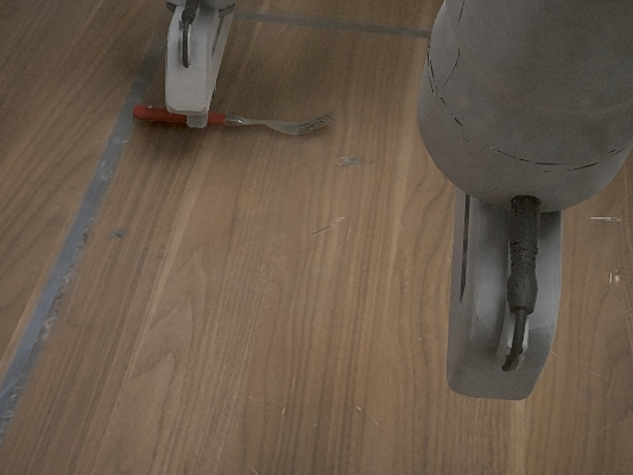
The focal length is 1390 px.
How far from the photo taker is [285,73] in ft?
4.52

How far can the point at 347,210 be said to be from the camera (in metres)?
1.18

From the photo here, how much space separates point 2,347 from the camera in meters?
1.01

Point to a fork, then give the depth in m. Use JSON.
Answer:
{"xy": [297, 132], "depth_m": 1.278}

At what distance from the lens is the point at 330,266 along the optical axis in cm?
111.6

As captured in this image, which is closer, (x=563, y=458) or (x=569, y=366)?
(x=563, y=458)

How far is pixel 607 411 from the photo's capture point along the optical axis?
992 mm

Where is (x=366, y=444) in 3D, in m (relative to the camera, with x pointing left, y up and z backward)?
(-0.034, -0.141, -0.949)

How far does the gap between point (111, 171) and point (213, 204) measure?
102 mm

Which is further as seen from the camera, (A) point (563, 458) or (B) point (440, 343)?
(B) point (440, 343)

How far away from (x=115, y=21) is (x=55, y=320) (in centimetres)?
49.9

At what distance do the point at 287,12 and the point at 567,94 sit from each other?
105.5 centimetres

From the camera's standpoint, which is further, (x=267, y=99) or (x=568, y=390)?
(x=267, y=99)

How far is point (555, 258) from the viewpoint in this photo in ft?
1.78

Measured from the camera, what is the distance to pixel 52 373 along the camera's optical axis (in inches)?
39.00

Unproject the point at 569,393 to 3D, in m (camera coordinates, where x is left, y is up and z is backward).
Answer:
(-0.183, -0.113, -1.005)

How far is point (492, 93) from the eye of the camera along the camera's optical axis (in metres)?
0.48

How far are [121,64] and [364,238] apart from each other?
1.192 ft
